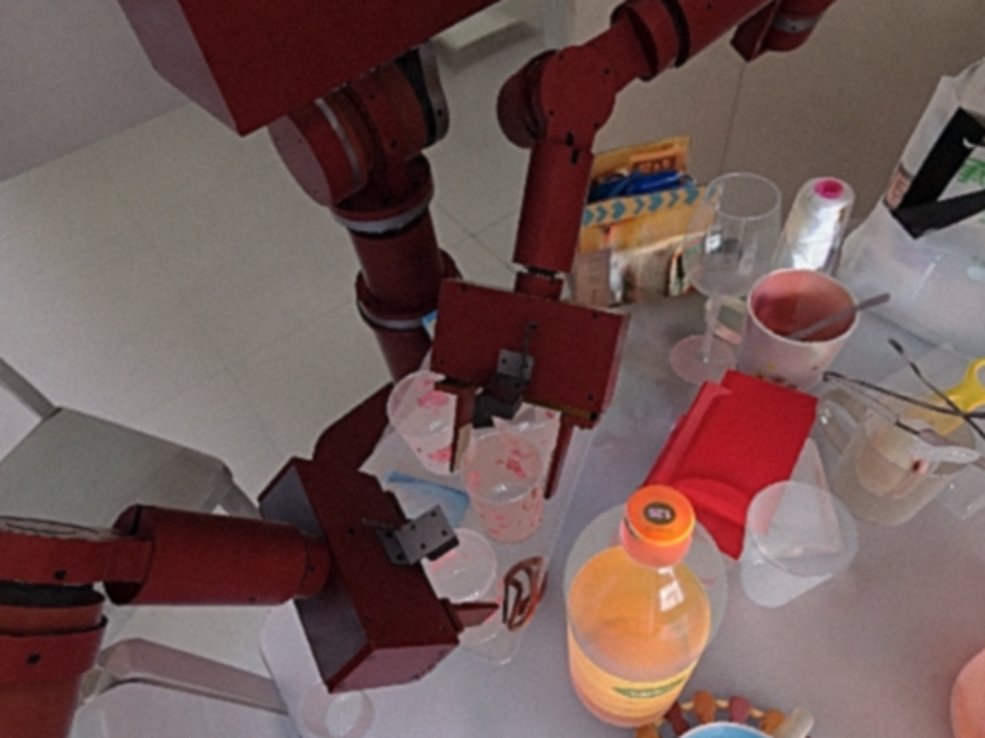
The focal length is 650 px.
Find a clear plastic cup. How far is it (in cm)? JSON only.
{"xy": [820, 546], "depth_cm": 49.7}
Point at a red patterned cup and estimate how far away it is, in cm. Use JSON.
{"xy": [507, 489], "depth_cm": 60.6}
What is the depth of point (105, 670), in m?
0.385
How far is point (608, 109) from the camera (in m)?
0.460
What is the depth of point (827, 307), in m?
0.632
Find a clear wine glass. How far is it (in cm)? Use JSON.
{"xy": [713, 262], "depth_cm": 53.2}
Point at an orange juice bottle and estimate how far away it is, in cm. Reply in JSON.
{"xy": [629, 666], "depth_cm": 33.8}
